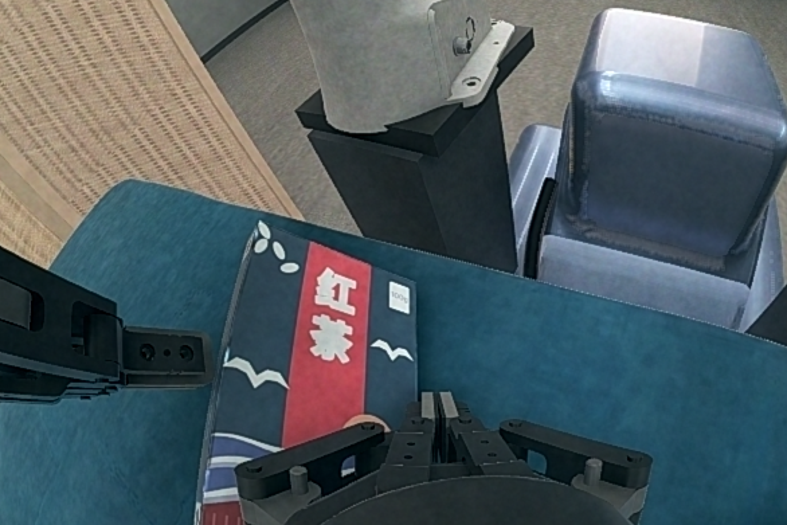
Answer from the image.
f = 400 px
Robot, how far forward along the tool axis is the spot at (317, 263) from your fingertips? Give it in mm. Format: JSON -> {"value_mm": 15}
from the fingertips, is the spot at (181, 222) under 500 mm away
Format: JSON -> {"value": true}
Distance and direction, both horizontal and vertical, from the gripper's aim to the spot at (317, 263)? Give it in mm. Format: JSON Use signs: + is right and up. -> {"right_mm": -58, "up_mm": 71}
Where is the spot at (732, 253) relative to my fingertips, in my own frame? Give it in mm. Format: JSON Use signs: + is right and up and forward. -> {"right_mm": 311, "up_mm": 82, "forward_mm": 140}
